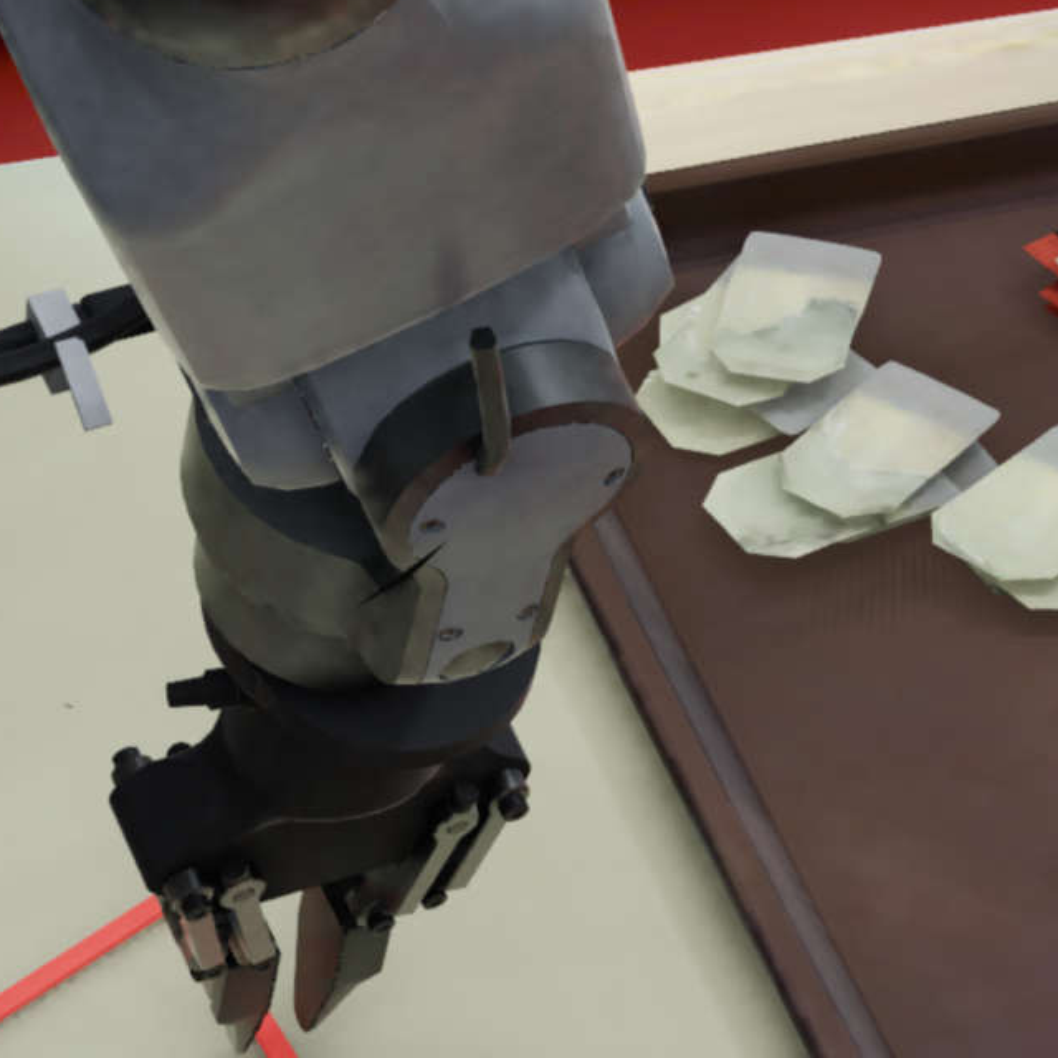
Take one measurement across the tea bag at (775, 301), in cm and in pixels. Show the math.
Physical span: about 3.7 cm
Opposite edges: (729, 286), (855, 328)
Span in the image = sqrt((855 - 729)^2 + (328 - 286)^2) = 133 px
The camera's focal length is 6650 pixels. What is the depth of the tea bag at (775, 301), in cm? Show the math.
Distance = focal length * physical span / span in the image = 6650 * 3.7 / 133 = 185.0 cm
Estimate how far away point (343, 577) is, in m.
1.349
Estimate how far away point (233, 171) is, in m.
1.109
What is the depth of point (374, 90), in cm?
110.2
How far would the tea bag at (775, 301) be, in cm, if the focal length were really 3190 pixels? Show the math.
Distance = focal length * physical span / span in the image = 3190 * 3.7 / 133 = 88.7 cm
